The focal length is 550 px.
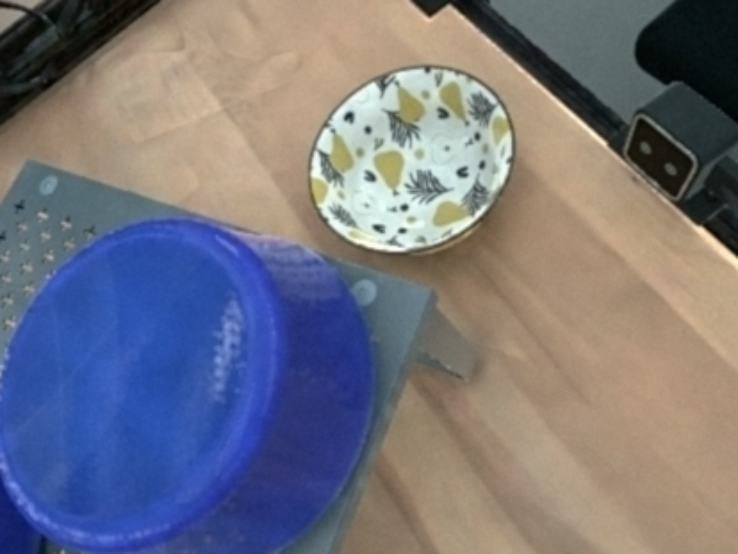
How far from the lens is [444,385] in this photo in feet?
1.027

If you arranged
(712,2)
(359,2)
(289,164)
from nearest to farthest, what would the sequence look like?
1. (289,164)
2. (359,2)
3. (712,2)

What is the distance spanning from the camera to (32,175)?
0.275 meters

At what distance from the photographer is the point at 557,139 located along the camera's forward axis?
33.7cm

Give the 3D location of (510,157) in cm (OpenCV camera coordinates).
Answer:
(7.6, -6.3, 28.3)

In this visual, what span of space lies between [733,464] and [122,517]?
0.869 feet

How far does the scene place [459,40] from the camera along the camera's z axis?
15.19 inches

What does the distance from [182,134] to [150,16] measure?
14.3cm

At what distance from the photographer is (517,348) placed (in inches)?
12.02

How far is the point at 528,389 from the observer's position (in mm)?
297

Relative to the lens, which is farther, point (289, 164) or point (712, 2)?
point (712, 2)

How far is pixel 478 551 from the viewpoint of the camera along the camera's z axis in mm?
281

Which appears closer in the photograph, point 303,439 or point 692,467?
point 303,439

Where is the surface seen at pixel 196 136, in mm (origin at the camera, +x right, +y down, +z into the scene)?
(-133, -110, 439)

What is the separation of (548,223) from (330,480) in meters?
0.215

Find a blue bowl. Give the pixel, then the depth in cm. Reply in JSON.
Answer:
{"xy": [131, 449], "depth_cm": 15.2}

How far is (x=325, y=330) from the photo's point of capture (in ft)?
0.557

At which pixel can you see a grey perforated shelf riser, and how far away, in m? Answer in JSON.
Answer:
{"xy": [418, 317], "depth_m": 0.187}

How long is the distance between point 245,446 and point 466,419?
186mm
